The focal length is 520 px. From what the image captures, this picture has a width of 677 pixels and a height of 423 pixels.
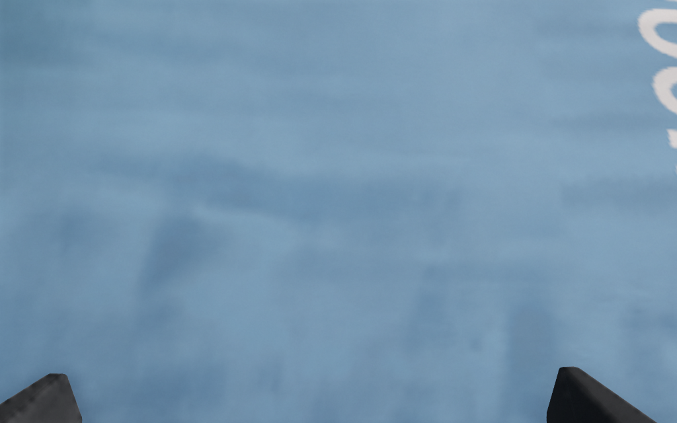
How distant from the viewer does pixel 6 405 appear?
0.08m

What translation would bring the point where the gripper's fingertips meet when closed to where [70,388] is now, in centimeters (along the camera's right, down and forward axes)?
(-4.4, -0.1, -0.1)

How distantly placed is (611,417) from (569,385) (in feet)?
0.04

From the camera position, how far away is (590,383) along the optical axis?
8.5 cm

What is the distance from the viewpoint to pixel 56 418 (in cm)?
9.2

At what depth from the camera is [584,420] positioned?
8.3cm

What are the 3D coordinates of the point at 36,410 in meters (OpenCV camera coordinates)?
(-0.050, 0.033, 0.086)

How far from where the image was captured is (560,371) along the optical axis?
0.09 m

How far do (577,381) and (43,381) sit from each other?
9.1 cm

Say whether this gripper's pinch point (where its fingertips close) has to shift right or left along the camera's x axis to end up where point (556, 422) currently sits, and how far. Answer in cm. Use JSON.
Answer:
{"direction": "right", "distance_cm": 4.4}

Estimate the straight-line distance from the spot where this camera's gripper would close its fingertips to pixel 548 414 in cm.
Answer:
4.5

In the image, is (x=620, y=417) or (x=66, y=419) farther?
(x=66, y=419)

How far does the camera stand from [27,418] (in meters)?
0.08

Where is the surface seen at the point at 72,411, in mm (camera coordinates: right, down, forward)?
(-50, 37, 98)

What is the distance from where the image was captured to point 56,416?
0.09 m

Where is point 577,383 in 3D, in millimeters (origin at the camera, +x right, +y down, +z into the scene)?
(39, 28, 86)

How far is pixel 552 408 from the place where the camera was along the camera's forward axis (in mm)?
96

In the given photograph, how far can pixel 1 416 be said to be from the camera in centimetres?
8.0
